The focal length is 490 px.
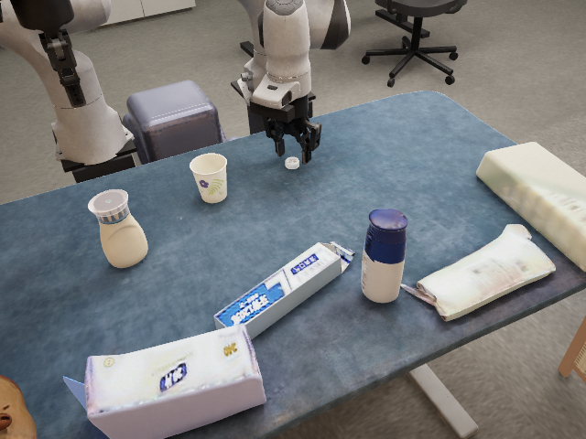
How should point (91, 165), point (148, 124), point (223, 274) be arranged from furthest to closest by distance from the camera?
point (148, 124), point (91, 165), point (223, 274)

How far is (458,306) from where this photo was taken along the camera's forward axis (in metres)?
0.77

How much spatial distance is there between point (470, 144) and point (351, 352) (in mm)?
643

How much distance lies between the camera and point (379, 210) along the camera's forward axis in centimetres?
71.8

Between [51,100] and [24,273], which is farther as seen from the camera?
[51,100]

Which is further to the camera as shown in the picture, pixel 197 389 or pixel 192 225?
pixel 192 225

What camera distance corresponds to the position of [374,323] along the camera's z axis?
2.556 feet

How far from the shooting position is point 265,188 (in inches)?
41.34

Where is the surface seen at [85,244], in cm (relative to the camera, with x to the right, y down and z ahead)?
(-40.3, 4.9, 94.2)

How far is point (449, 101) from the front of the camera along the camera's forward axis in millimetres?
1301

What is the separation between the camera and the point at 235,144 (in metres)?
1.18

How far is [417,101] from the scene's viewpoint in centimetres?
130.4

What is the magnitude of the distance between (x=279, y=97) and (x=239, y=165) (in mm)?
248

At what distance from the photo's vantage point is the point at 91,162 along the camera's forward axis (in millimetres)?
1137

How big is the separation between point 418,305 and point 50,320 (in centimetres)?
61.3

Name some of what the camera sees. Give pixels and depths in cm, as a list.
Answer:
- paper cup (210,179): 97.1 cm
- light purple wipes pack (139,380): 60.5 cm
- cream rectangular package (525,187): 91.7 cm
- cream flat packet (509,262): 83.7 cm
- cream bottle (114,241): 84.2 cm

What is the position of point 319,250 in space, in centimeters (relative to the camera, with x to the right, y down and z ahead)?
(4.5, 5.3, 84.2)

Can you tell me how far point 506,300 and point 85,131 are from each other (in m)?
0.94
